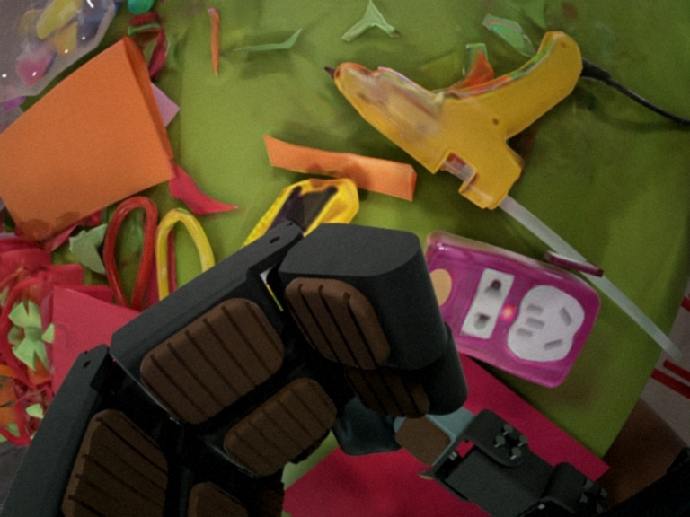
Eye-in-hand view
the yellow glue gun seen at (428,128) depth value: 0.154 m
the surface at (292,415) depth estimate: 0.069 m
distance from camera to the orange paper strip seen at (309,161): 0.182 m
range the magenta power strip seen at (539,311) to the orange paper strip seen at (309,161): 0.142 m
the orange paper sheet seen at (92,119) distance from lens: 0.177 m
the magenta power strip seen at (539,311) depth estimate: 0.147 m
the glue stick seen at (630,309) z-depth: 0.157 m
